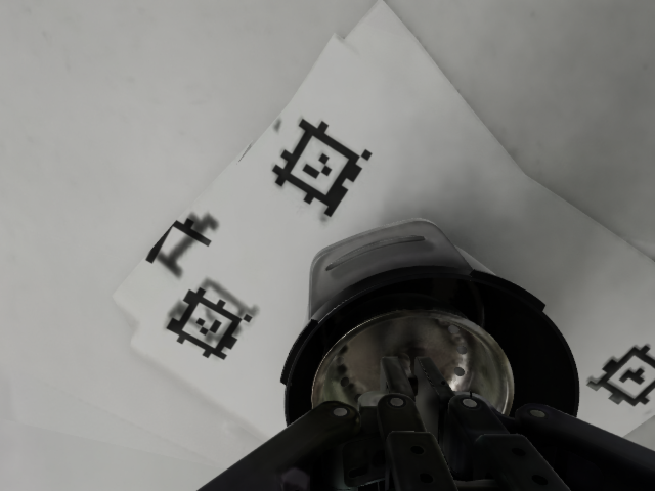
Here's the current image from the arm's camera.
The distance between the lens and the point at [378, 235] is 133 mm.
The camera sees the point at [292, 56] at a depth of 185 mm.
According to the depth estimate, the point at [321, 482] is 116 mm from the camera.
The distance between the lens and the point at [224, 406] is 242 mm.
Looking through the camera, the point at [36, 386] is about 243 mm away.
